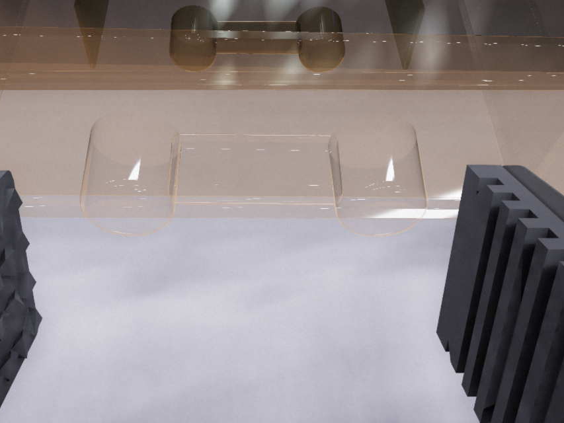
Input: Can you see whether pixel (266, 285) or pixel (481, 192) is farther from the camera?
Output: pixel (266, 285)
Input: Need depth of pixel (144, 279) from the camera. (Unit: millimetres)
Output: about 107 millimeters
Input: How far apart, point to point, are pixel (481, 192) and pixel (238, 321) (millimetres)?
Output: about 53 millimeters
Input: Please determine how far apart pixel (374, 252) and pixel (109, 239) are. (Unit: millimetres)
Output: about 51 millimeters
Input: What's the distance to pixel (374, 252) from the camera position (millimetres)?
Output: about 113 millimeters
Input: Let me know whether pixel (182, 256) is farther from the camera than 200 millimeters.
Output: nope
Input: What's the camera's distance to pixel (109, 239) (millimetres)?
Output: about 112 millimeters
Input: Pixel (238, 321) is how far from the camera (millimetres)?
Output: about 103 millimeters
